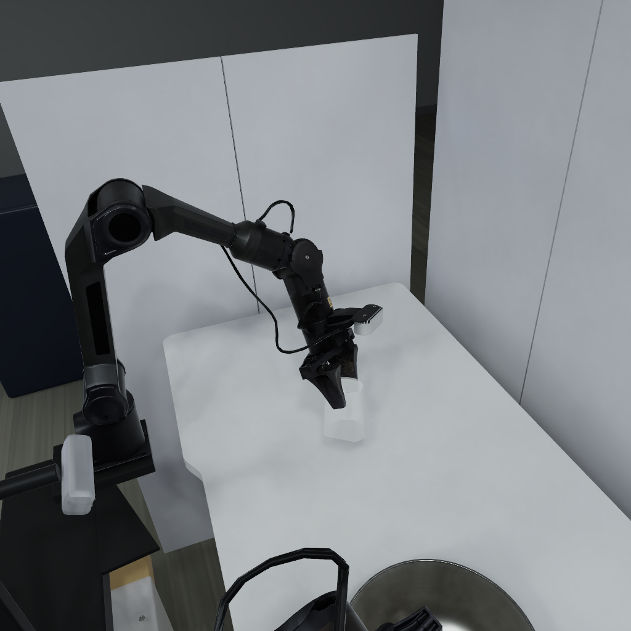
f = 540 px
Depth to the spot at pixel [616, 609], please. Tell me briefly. About 68 centimetres.
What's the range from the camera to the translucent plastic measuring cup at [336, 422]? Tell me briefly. I'd estimate 83 centimetres.
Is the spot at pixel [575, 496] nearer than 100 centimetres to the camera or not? Yes
